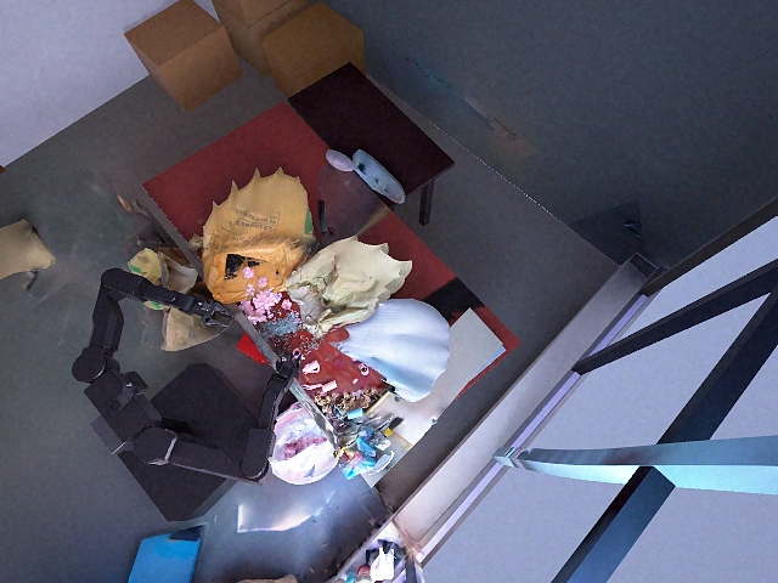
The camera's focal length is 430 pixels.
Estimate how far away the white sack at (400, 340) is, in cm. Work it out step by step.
True span ≈ 35.9 cm
Opposite edges: (369, 315), (440, 373)
Span in the image = √((440 - 369)² + (373 - 315)²) = 92 px
Depth = focal length · true span / span in the image = 430 · 35.9 / 92 = 167.8 cm
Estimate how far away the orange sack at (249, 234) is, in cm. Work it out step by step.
True span ≈ 51.5 cm
Opposite edges: (204, 246), (311, 219)
Span in the image = √((311 - 204)² + (246 - 219)²) = 110 px
Depth = focal length · true span / span in the image = 430 · 51.5 / 110 = 201.3 cm
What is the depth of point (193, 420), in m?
2.24
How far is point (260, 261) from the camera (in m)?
2.07
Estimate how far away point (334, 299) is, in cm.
191.0
